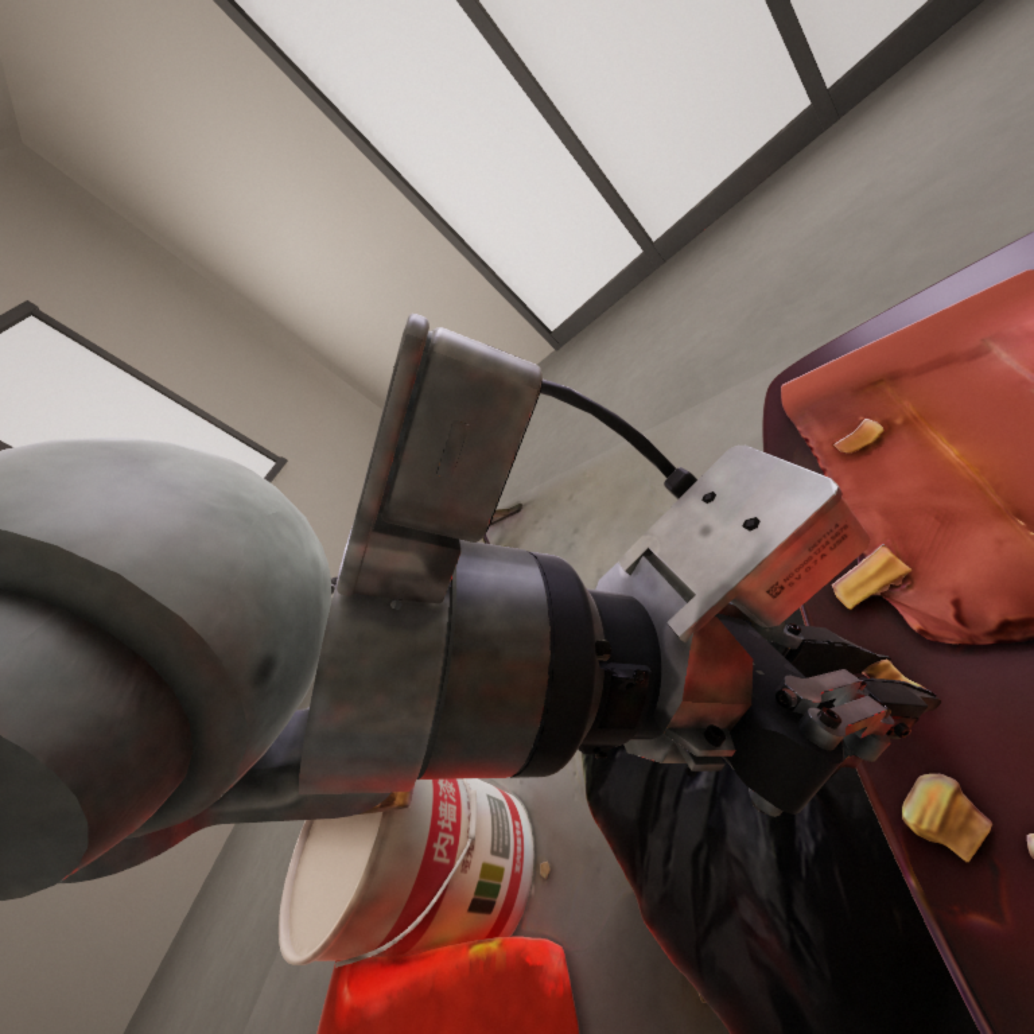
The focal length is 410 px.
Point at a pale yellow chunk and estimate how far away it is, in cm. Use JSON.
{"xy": [955, 815], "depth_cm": 16.9}
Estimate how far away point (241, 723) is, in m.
0.087
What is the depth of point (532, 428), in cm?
209.5
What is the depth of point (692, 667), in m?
0.118
